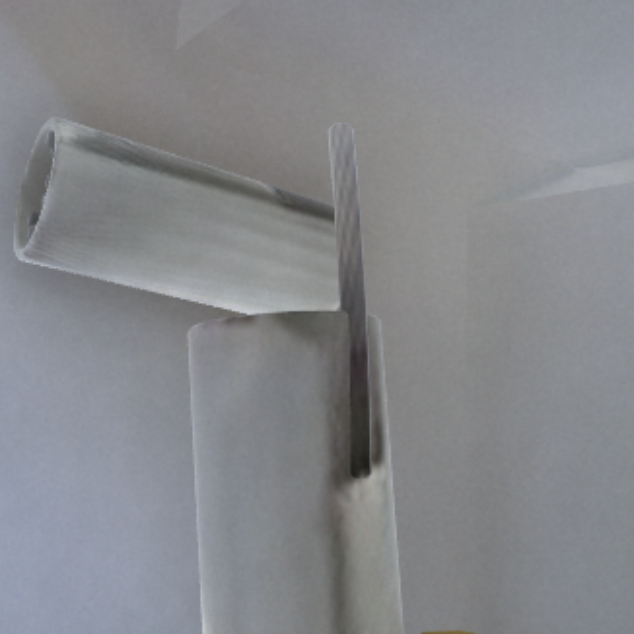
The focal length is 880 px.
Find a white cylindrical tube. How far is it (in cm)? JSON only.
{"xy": [267, 498], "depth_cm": 8.2}
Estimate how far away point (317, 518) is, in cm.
8.1
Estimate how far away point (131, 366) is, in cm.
13.9
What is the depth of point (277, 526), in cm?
8.1
